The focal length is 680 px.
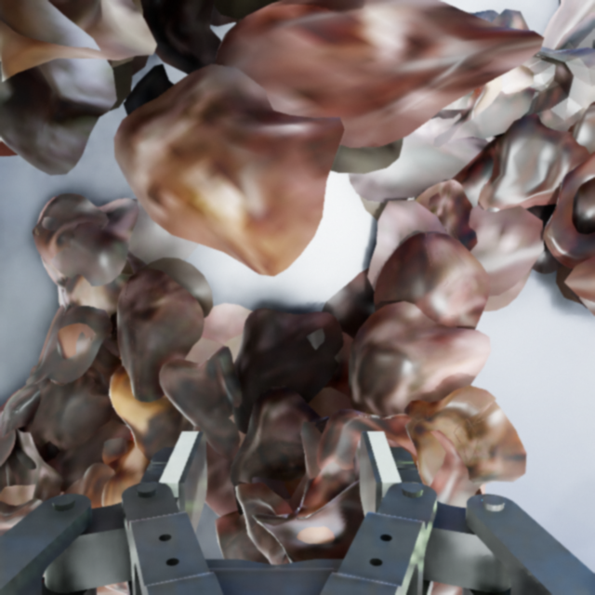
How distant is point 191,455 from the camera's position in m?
0.19

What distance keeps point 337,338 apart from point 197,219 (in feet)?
0.34

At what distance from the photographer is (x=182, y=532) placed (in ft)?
0.46

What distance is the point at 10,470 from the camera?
339 mm

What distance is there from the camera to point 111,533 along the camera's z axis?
159 mm

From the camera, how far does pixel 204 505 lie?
35.8cm

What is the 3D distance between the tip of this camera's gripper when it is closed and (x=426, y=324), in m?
0.09

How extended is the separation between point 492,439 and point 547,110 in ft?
0.50

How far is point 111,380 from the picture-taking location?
1.037 feet

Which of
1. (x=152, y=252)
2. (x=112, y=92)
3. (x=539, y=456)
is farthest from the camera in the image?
(x=539, y=456)

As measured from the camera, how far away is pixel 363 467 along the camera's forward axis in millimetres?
203

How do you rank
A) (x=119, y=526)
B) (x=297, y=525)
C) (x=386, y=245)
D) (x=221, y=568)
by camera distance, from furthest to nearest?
1. (x=386, y=245)
2. (x=297, y=525)
3. (x=119, y=526)
4. (x=221, y=568)

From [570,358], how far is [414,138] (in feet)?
0.45

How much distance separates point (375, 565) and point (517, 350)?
23.0cm

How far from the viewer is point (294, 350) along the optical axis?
0.29 metres

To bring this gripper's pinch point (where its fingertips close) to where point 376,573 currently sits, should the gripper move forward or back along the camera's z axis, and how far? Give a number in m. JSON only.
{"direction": "back", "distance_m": 0.082}

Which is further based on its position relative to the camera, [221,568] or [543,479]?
[543,479]

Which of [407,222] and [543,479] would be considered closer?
[407,222]

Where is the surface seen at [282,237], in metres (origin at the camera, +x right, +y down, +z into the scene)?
(-0.005, -0.019, 0.214)

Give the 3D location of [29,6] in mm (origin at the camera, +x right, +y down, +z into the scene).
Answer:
(-68, -74, 172)

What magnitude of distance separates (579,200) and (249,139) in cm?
15.5

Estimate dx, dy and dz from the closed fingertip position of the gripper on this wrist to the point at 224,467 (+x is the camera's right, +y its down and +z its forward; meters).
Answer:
(-0.029, 0.026, 0.103)

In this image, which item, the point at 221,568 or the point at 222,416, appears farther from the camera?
the point at 222,416

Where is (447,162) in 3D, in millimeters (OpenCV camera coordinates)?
(69, -62, 311)

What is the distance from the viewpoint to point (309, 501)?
0.801 ft

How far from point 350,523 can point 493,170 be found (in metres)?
0.17

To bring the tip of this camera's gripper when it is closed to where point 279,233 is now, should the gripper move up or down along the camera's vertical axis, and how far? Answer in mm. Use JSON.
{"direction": "up", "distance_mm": 72}
